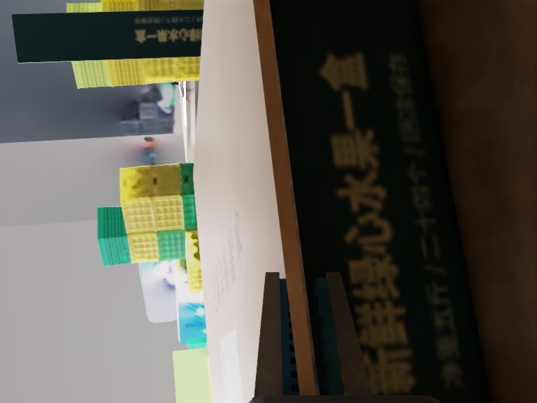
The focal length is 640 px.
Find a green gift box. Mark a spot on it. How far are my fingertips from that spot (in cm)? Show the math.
Where the fingertips would meet: at (302, 301), depth: about 16.8 cm
Green gift box: at (70, 40), depth: about 89.6 cm
Ahead = object depth - fingertip depth = 89.6 - 16.8 = 72.8 cm
Right of the fingertips: about -28.6 cm
Down from the fingertips: about -25.1 cm
Straight-line distance = sqrt(ahead^2 + right^2 + down^2) = sqrt(72.8^2 + (-28.6)^2 + (-25.1)^2) = 82.1 cm
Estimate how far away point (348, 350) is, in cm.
13.8
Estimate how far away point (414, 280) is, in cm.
21.9
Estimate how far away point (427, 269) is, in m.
0.220
